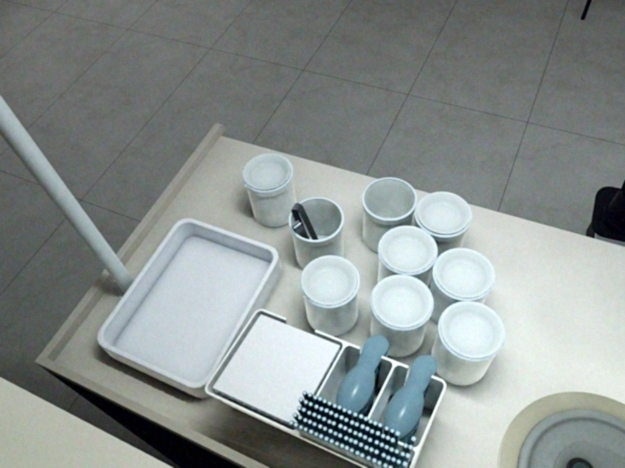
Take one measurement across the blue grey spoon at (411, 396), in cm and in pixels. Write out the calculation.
Real size ≈ 4.2 cm
Opposite edges: (398, 390), (423, 402)
Size in the image = √((423 - 398)² + (402 - 390)²) = 28 px
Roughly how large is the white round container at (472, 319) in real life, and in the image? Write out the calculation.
Real size ≈ 9.9 cm
Opposite edges: (441, 330), (503, 330)
Size in the image = 503 - 441 = 62 px
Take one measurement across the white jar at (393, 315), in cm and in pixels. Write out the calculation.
Real size ≈ 9.9 cm
Opposite edges: (371, 315), (430, 315)
Size in the image = 430 - 371 = 59 px
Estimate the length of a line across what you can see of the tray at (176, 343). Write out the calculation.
Real size ≈ 32.8 cm
Opposite edges: (147, 374), (232, 232)
Size in the image = √((232 - 147)² + (374 - 232)²) = 165 px
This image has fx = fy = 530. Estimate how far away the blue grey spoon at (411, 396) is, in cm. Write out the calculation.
Depth = focal length × real size / size in the image = 530 × 4.2 / 28 = 79.5 cm
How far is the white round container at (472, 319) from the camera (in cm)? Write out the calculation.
Depth = focal length × real size / size in the image = 530 × 9.9 / 62 = 84.6 cm
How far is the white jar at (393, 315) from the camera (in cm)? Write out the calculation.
Depth = focal length × real size / size in the image = 530 × 9.9 / 59 = 88.9 cm
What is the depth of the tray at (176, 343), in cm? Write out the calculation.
Depth = focal length × real size / size in the image = 530 × 32.8 / 165 = 105.4 cm
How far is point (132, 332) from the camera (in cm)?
107.1
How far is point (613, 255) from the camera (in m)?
1.08
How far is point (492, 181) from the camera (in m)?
2.39
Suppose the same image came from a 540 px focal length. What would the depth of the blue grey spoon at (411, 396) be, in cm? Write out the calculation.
Depth = focal length × real size / size in the image = 540 × 4.2 / 28 = 81.0 cm
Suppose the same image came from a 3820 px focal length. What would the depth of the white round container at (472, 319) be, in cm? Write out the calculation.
Depth = focal length × real size / size in the image = 3820 × 9.9 / 62 = 610.0 cm
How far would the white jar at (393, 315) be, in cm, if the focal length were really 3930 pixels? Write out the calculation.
Depth = focal length × real size / size in the image = 3930 × 9.9 / 59 = 659.4 cm
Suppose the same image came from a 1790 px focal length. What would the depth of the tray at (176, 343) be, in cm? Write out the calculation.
Depth = focal length × real size / size in the image = 1790 × 32.8 / 165 = 355.8 cm
